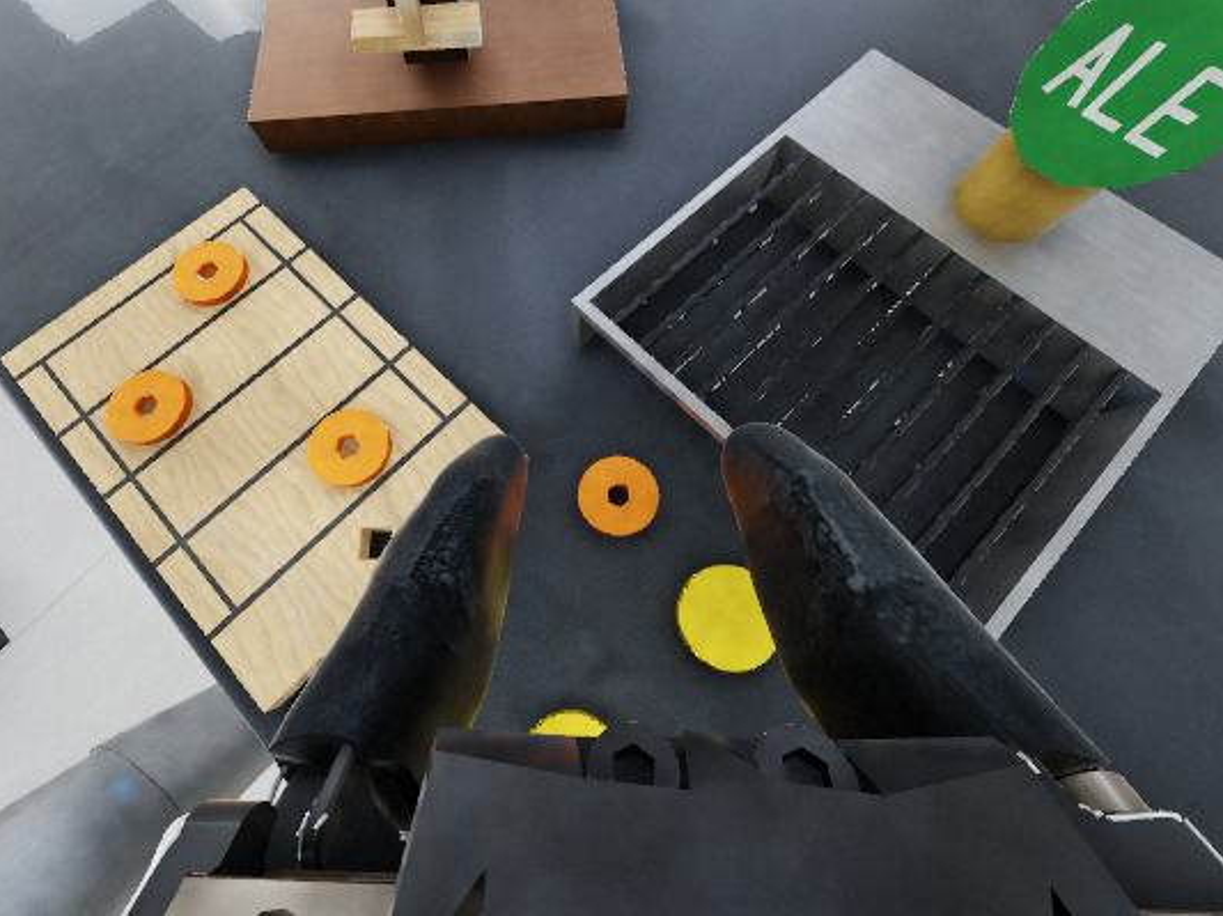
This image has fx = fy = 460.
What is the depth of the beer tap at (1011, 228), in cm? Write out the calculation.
Actual span: about 14.4 cm
Endpoints: (826, 88), (1199, 370)
Span in pixels = sqrt((1199 - 826)^2 + (370 - 88)^2) = 468 px
Depth = focal length * actual span / span in pixels = 460 * 14.4 / 468 = 14.2 cm
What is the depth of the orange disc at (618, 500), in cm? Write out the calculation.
Actual span: about 2.6 cm
Endpoints: (618, 456), (618, 537)
Span in pixels = 537 - 456 = 81 px
Depth = focal length * actual span / span in pixels = 460 * 2.6 / 81 = 14.8 cm
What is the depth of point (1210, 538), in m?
0.144
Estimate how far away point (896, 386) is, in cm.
16.0
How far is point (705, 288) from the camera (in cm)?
14.4
